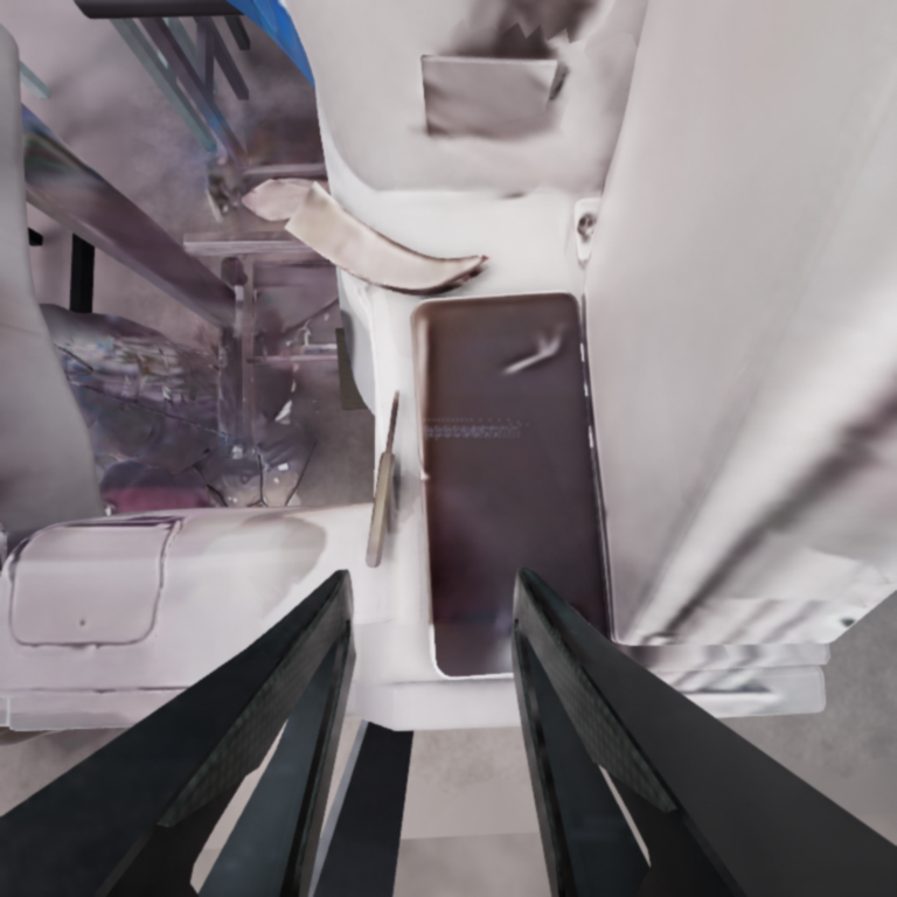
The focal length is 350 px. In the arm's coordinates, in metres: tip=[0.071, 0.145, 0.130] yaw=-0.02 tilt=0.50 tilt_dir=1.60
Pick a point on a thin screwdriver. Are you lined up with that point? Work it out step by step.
Thin screwdriver: pixel (381, 500)
Going straight down, the gripper lands at: (436, 548)
Offset right in the image ≈ -0.023 m
Offset up in the image ≈ 0.020 m
Image right, in the arm's axes = (cos(yaw), sin(yaw)) = (cos(-0.02), sin(-0.02)) = (1.000, -0.020)
Image up, in the arm's axes = (-sin(yaw), cos(yaw)) = (0.020, 1.000)
Move = offset right × image right + offset up × image up = -0.023 × (1.000, -0.020) + 0.020 × (0.020, 1.000) = (-0.023, 0.020) m
New position = tip + move = (0.071, 0.145) + (-0.023, 0.020) = (0.048, 0.165) m
Distance to move = √((-0.023)² + 0.020²) = 0.030 m
Lined up (within 0.02 m)? 0.030 ≥ 0.02, so no
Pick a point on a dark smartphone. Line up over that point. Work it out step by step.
Dark smartphone: pixel (508, 383)
Going straight down, the gripper lands at: (436, 548)
Offset right in the image ≈ 0.032 m
Offset up in the image ≈ 0.070 m
Image right, in the arm's axes = (cos(yaw), sin(yaw)) = (cos(-0.02), sin(-0.02)) = (1.000, -0.020)
Image up, in the arm's axes = (-sin(yaw), cos(yaw)) = (0.020, 1.000)
Move = offset right × image right + offset up × image up = 0.032 × (1.000, -0.020) + 0.070 × (0.020, 1.000) = (0.033, 0.069) m
New position = tip + move = (0.071, 0.145) + (0.033, 0.069) = (0.104, 0.214) m
Distance to move = √(0.033² + 0.069²) = 0.076 m
Lined up before moving (within 0.02 m)? 0.076 ≥ 0.02, so no
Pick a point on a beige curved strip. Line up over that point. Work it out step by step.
Beige curved strip: pixel (370, 251)
Going straight down, the gripper lands at: (436, 548)
Offset right in the image ≈ -0.030 m
Offset up in the image ≈ 0.132 m
Image right, in the arm's axes = (cos(yaw), sin(yaw)) = (cos(-0.02), sin(-0.02)) = (1.000, -0.020)
Image up, in the arm's axes = (-sin(yaw), cos(yaw)) = (0.020, 1.000)
Move = offset right × image right + offset up × image up = -0.030 × (1.000, -0.020) + 0.132 × (0.020, 1.000) = (-0.027, 0.133) m
New position = tip + move = (0.071, 0.145) + (-0.027, 0.133) = (0.044, 0.278) m
Distance to move = √((-0.027)² + 0.133²) = 0.136 m
Lined up before moving (within 0.02 m)? 0.136 ≥ 0.02, so no
